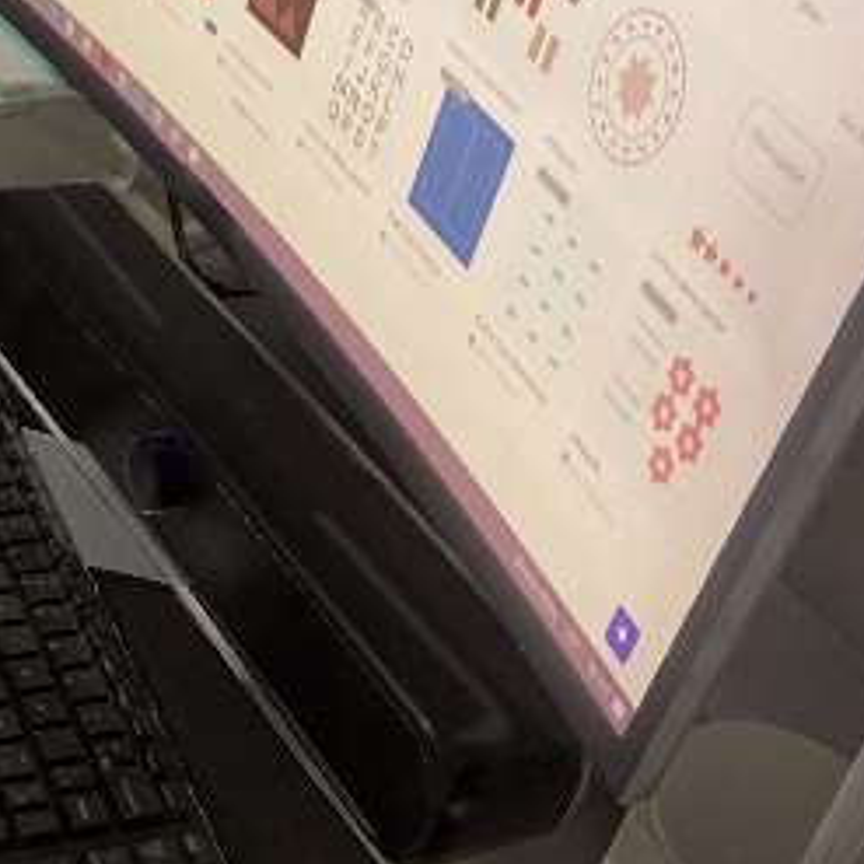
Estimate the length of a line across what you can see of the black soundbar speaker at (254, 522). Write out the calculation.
Physical span ≈ 8.8 cm
Opposite edges: (182, 577), (356, 446)
Span in pixels = √((356 - 182)² + (577 - 446)²) = 218 px
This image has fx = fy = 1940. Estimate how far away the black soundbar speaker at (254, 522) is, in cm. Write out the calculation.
Depth = focal length × physical span / span in pixels = 1940 × 8.8 / 218 = 78.3 cm
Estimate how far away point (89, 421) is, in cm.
83.9
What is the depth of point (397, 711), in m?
0.671
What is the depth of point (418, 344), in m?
0.644
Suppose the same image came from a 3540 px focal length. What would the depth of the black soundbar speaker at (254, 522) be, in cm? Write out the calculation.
Depth = focal length × physical span / span in pixels = 3540 × 8.8 / 218 = 142.9 cm
